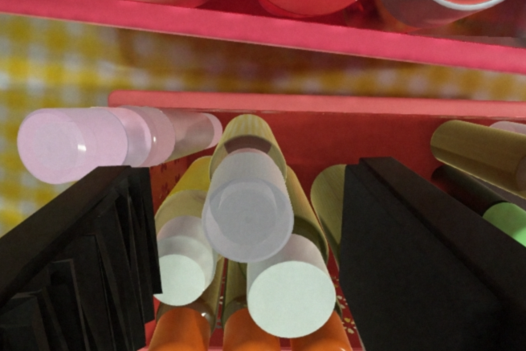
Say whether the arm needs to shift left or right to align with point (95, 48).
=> Left
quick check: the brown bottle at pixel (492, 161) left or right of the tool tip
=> Right
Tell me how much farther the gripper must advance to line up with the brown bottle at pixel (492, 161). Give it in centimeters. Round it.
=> Approximately 10 centimeters
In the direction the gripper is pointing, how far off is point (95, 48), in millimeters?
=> Approximately 168 millimeters
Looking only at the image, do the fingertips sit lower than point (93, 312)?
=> No
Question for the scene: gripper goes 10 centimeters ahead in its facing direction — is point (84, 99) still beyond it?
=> Yes
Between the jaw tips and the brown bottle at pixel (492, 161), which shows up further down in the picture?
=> The jaw tips
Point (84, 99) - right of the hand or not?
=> No
